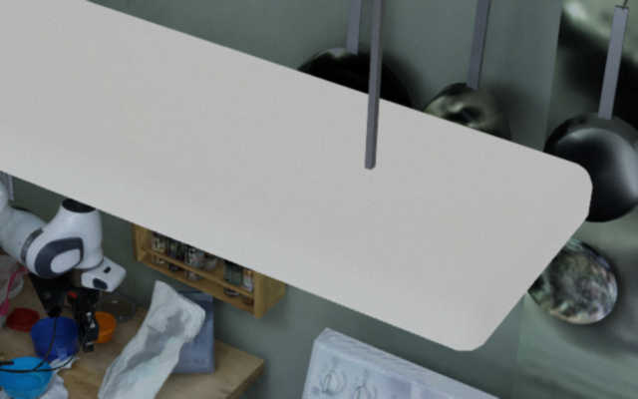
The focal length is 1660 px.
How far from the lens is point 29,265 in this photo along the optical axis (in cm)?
329.5

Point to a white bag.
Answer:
(149,374)

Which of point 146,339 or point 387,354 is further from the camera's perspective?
point 146,339

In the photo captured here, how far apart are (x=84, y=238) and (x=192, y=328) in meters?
0.332

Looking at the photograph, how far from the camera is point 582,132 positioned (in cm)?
274.7

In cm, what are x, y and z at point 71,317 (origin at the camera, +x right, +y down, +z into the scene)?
(-55.8, 26.6, 374.8)

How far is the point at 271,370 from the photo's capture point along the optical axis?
3.685 m

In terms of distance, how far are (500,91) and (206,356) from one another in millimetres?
976

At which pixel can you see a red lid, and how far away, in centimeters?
(18, 315), 373.9 centimeters

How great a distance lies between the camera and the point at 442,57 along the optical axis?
302.2cm

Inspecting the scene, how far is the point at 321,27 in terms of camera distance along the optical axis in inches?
123.41

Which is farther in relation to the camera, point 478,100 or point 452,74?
point 452,74

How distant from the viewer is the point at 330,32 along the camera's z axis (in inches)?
123.19

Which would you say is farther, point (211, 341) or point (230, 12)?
point (211, 341)

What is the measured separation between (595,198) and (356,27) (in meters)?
0.534

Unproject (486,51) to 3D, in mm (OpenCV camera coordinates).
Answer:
(299, -264, 2964)

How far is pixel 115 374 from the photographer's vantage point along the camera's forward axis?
3.497 m

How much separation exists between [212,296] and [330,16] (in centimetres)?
82.8

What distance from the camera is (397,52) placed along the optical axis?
3.070 m
